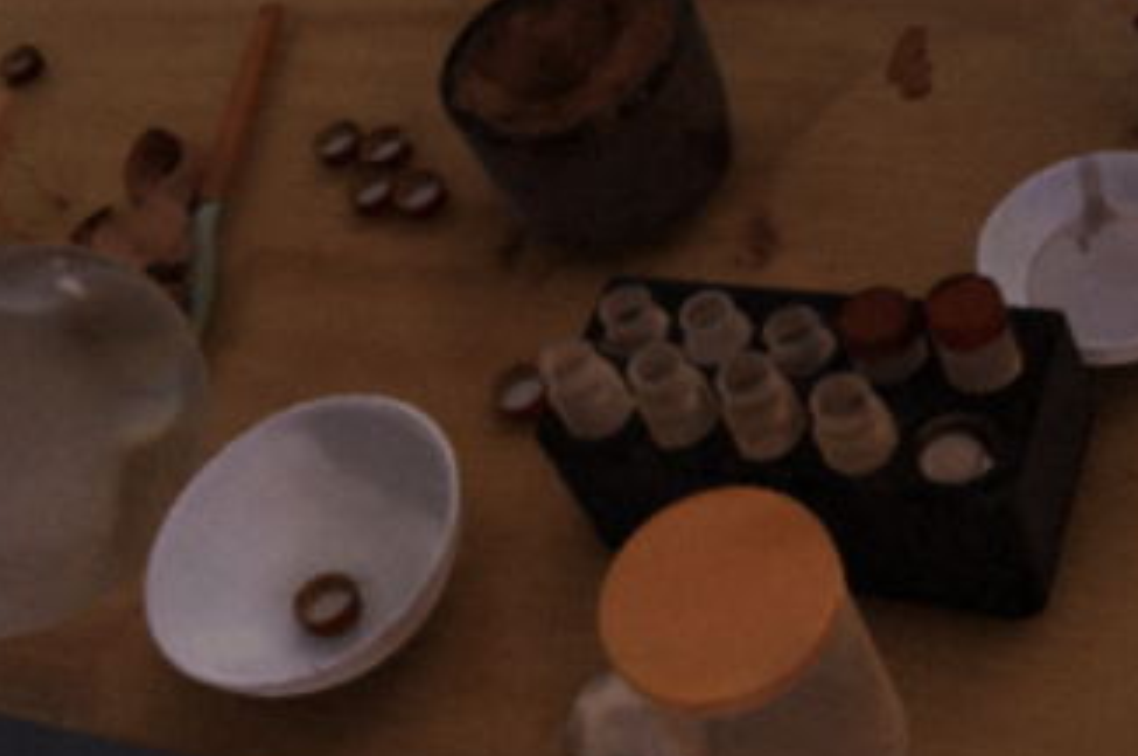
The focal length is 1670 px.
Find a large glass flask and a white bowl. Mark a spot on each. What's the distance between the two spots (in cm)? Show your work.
Large glass flask: at (57, 421), depth ~ 73.2 cm
White bowl: at (229, 621), depth ~ 76.0 cm
Difference in the image plane ~ 11.4 cm
Depth difference = 76.0 - 73.2 = 2.8 cm
Total distance = sqrt(difference in the image plane**2 + depth difference**2) = sqrt(11.4**2 + 2.8**2) = 11.7 cm
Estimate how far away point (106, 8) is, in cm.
117.8
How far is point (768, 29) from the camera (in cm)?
96.3
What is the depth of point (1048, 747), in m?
0.639
